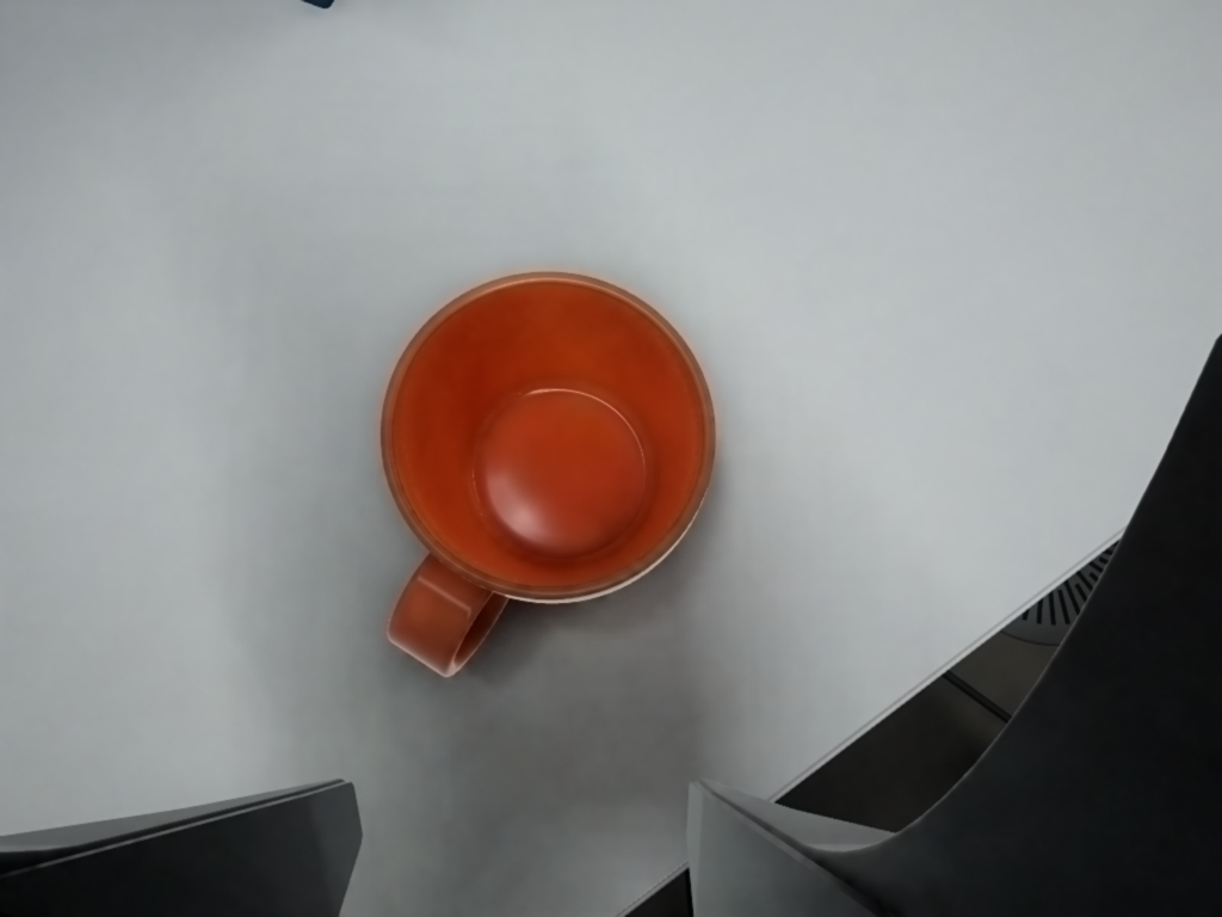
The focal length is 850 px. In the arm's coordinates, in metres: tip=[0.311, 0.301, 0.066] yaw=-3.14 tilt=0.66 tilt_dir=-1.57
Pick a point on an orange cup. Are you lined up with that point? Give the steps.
Orange cup: pixel (573, 434)
Going straight down, the gripper lands at: (549, 753)
Offset right in the image ≈ 0.005 m
Offset up in the image ≈ 0.068 m
Image right, in the arm's axes = (cos(yaw), sin(yaw)) = (cos(-3.14), sin(-3.14)) = (-1.000, -0.002)
Image up, in the arm's axes = (-sin(yaw), cos(yaw)) = (0.002, -1.000)
Move = offset right × image right + offset up × image up = 0.005 × (-1.000, -0.002) + 0.068 × (0.002, -1.000) = (-0.005, -0.068) m
Goal = tip + move = (0.311, 0.301) + (-0.005, -0.068) = (0.306, 0.233) m
Distance to move = √((-0.005)² + (-0.068)²) = 0.068 m
Lined up (within 0.02 m)? 0.068 ≥ 0.02, so no
